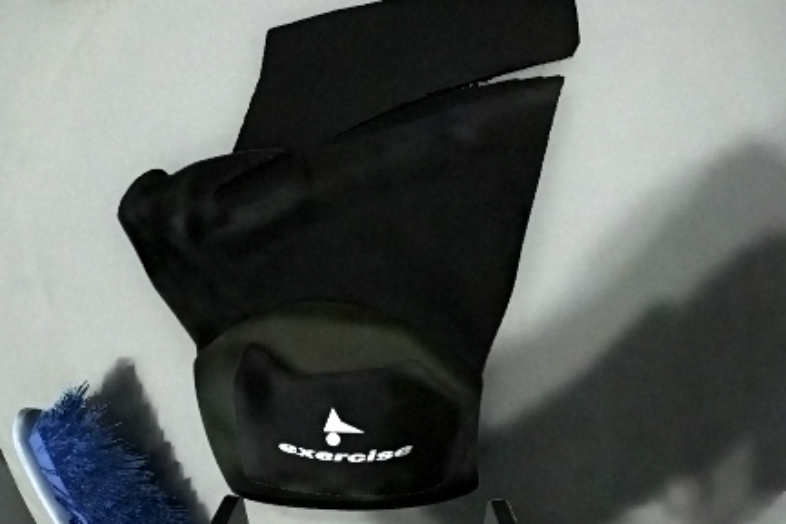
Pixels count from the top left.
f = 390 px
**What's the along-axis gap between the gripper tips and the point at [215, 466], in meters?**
0.017 meters

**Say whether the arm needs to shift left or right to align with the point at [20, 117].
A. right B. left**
B. left

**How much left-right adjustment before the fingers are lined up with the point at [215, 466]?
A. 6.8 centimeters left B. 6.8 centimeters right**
A. 6.8 centimeters left

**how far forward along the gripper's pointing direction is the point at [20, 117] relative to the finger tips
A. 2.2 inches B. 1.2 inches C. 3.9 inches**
B. 1.2 inches

